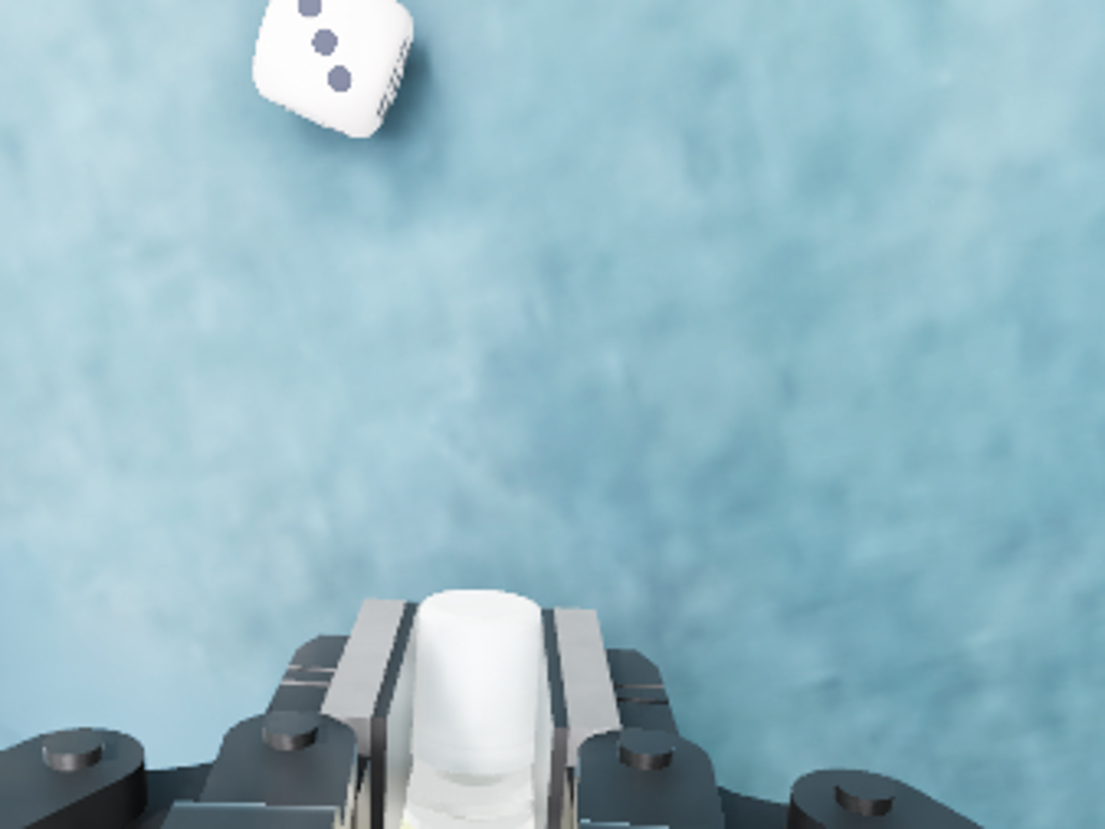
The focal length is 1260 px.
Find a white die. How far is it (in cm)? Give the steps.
Pixel: (349, 44)
Edge pixels: (266, 19), (399, 78)
Apparent size = sqrt((399 - 266)**2 + (78 - 19)**2) = 145 px
Actual size ~ 2.0 cm
Distance = focal length * actual size / apparent size = 1260 * 2.0 / 145 = 17.4 cm
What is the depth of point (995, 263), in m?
0.187
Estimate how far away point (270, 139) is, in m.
0.187
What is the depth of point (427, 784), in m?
0.152
